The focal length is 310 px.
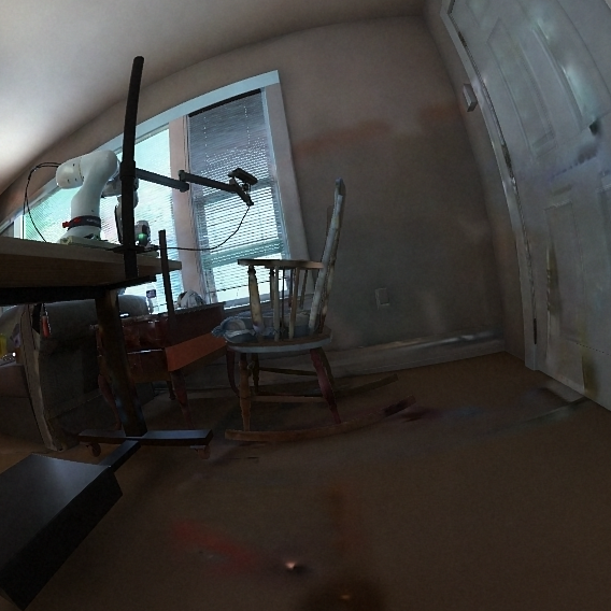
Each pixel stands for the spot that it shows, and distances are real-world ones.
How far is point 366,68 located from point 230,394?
223.8 cm

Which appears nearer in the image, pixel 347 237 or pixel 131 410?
pixel 131 410

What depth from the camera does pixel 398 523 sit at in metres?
0.561

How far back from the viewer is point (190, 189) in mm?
1876

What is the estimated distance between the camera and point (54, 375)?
111.9 cm

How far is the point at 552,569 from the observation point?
277 millimetres

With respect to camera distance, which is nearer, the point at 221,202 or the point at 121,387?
the point at 121,387

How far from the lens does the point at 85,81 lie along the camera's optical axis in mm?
1532

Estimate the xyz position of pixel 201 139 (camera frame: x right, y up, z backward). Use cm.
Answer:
(-72.5, 112.8, -184.7)

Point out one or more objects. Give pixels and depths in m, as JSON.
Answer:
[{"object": "rocking chair", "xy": [316, 337], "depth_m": 1.088}, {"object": "window blinds", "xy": [244, 119], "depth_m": 1.781}]

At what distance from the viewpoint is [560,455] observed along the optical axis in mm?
572

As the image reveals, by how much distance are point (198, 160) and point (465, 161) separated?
1.693 meters

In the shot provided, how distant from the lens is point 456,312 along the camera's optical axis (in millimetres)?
1641

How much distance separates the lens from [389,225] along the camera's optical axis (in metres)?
1.670

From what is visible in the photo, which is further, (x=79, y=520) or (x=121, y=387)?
(x=121, y=387)

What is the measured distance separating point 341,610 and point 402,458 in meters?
0.536

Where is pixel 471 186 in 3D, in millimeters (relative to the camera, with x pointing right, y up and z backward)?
(963, 699, -1550)

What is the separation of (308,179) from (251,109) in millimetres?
663
